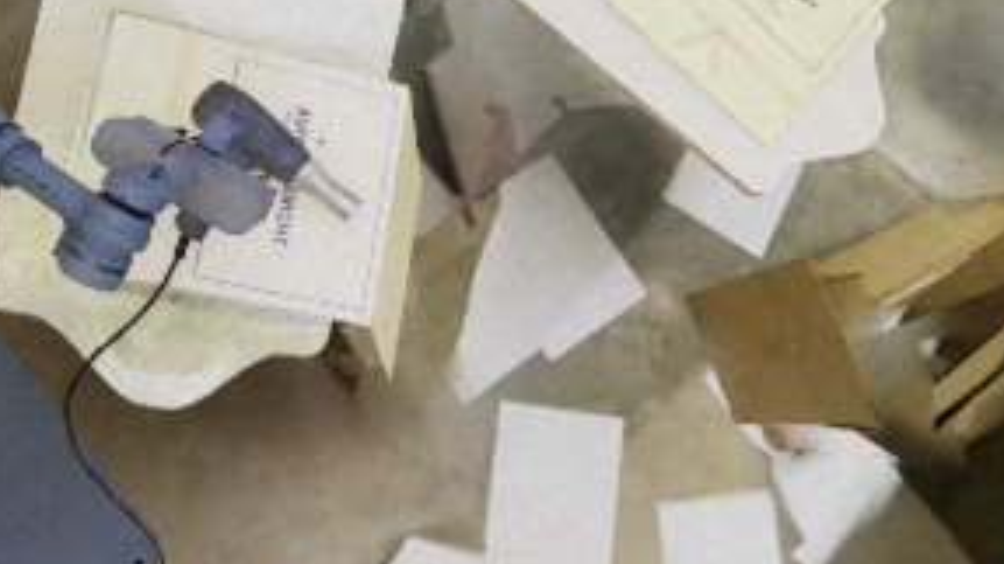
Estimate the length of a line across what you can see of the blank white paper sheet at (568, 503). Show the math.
True size ≈ 24.9 cm
Endpoints: (490, 496), (614, 508)
Apparent size = √((614 - 490)² + (508 - 496)²) = 125 px
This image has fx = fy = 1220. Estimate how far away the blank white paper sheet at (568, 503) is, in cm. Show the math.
Depth = focal length · true size / apparent size = 1220 · 24.9 / 125 = 243.0 cm
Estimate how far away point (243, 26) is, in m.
1.434
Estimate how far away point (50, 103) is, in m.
1.342
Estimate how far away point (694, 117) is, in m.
1.613
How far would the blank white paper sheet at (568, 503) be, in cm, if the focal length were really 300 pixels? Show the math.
Depth = focal length · true size / apparent size = 300 · 24.9 / 125 = 59.8 cm
